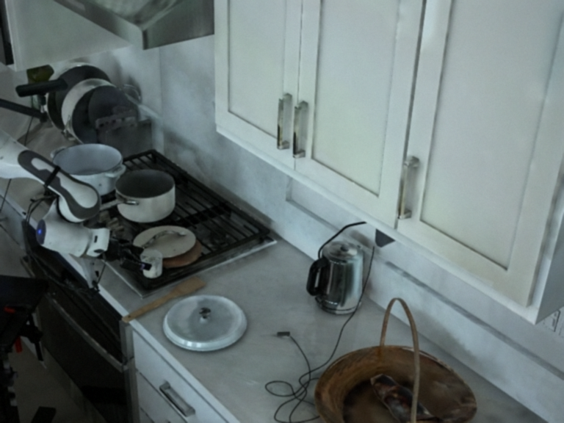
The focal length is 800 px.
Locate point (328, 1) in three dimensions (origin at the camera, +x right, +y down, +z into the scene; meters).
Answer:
(0.104, -0.468, 1.773)

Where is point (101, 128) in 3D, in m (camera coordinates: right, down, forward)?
(-0.727, -0.336, 3.217)

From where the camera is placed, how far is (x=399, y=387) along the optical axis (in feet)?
6.623

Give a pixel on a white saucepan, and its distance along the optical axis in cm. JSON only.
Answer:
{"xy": [156, 186], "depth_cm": 283.0}

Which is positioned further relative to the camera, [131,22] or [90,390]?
[90,390]

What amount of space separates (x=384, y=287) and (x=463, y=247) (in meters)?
0.745

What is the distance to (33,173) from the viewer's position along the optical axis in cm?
218.4

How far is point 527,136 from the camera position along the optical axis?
4.825 ft

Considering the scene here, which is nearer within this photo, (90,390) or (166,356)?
(166,356)

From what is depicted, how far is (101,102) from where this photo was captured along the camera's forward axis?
330.0cm

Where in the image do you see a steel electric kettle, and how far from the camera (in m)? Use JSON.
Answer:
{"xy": [339, 288], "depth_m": 2.352}

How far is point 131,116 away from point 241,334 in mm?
1342

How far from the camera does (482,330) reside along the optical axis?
84.11 inches

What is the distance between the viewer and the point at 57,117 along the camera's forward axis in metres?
3.327

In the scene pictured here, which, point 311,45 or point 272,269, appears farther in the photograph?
point 272,269

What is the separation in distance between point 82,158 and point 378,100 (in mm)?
1556

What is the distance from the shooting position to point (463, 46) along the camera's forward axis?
1.521 metres

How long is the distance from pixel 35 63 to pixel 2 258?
101.0 cm

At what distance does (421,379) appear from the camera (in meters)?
2.131

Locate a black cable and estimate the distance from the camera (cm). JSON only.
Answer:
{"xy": [286, 334], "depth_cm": 230.4}
